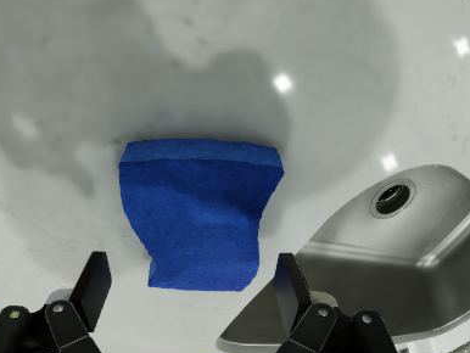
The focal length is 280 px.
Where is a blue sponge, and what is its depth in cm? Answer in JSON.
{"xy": [192, 216], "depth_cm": 13.9}
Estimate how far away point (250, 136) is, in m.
0.133
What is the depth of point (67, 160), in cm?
14.3
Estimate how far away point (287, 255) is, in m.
0.128
